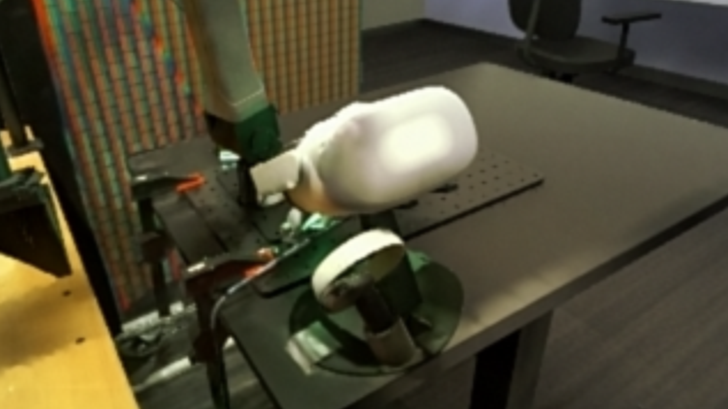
Measured along its longest side, the white vr headset at <373, 166> is about 20.9cm.
